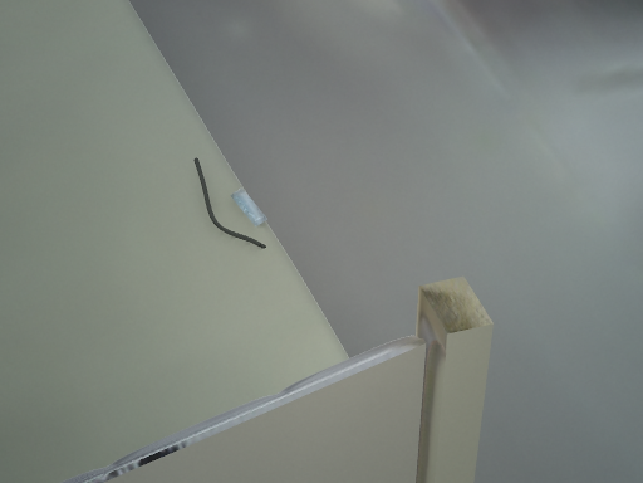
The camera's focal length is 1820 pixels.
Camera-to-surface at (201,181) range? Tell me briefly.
About 221 cm from the camera.
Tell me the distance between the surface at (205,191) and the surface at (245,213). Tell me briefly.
Around 6 cm, point to point.
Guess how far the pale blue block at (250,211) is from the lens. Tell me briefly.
218 cm, roughly.
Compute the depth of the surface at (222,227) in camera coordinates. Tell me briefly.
Depth: 217 cm.
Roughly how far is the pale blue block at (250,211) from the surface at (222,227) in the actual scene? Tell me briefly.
Around 4 cm.
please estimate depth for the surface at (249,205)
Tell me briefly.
About 219 cm from the camera.
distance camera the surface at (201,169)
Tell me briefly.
Roughly 223 cm.
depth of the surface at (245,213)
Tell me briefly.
Maybe 218 cm.
